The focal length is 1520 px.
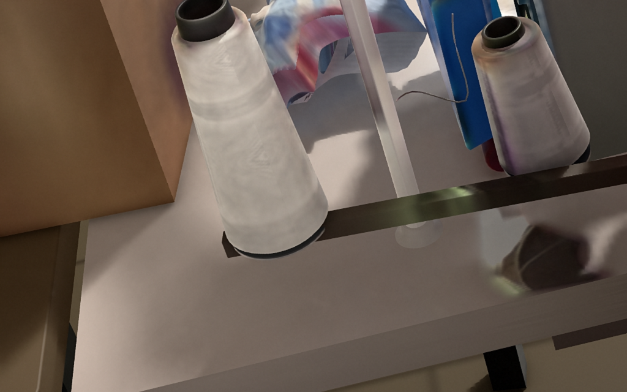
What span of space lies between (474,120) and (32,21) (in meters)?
0.337

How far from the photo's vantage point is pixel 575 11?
1119mm

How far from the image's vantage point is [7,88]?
1163mm

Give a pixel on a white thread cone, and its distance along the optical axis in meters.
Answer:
[258,175], 0.985 meters

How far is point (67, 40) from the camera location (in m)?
1.137

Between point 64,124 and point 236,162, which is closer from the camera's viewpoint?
point 236,162

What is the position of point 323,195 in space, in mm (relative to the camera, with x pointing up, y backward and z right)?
(0, -1036, 7)

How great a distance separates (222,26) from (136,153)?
282 millimetres

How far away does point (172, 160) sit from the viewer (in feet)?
4.053

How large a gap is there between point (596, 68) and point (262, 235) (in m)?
0.309

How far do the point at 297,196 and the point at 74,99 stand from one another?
24.9 centimetres

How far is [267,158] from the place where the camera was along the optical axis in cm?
98.1

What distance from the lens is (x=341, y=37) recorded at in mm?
1225

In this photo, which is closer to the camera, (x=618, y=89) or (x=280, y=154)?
(x=280, y=154)

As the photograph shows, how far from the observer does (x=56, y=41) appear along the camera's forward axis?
1.138 metres

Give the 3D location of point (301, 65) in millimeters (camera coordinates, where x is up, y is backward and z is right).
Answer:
(106, -1225, -10)

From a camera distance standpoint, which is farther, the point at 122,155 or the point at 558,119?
the point at 122,155

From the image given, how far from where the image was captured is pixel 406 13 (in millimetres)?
1217
